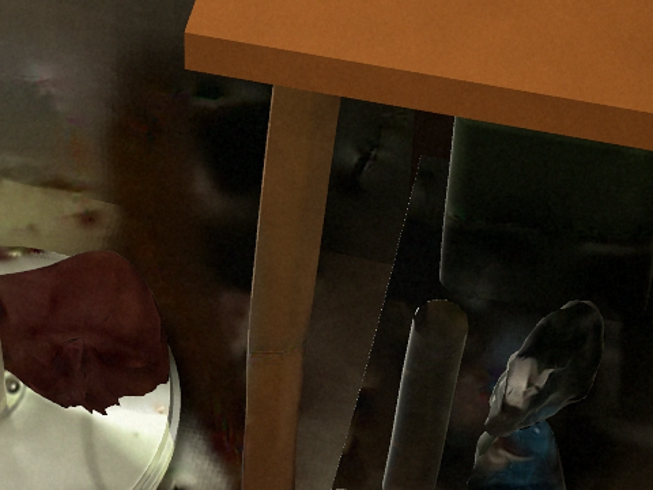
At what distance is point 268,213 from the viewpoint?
2.129 metres

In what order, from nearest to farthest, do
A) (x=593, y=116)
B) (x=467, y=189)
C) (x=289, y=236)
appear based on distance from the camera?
(x=593, y=116) < (x=289, y=236) < (x=467, y=189)

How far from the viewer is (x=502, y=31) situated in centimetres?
192.8

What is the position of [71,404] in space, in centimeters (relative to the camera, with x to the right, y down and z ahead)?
(-21.2, 13.3, 277.5)

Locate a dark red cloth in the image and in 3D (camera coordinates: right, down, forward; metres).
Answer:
(57,321), at (-0.226, 0.065, 2.811)

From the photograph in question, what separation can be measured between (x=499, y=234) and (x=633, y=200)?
119 millimetres

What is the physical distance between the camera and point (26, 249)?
2911 millimetres

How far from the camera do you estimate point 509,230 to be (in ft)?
8.403

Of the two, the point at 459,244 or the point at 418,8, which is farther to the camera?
the point at 459,244

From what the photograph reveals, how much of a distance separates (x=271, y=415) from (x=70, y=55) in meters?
0.616

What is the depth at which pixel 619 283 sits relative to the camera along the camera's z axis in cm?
258.3

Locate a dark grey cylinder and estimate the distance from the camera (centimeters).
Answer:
(426, 426), 235.5 centimeters

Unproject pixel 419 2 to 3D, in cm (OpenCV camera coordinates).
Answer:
(5.4, -14.1, 194.3)

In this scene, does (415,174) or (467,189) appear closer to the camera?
(467,189)

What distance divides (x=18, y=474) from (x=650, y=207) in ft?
1.911

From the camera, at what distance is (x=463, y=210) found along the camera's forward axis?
8.380 feet

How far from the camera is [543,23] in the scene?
1.934 m

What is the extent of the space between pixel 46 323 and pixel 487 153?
49.1cm

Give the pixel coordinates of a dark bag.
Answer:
[573, 328]

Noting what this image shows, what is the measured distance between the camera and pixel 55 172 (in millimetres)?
2989
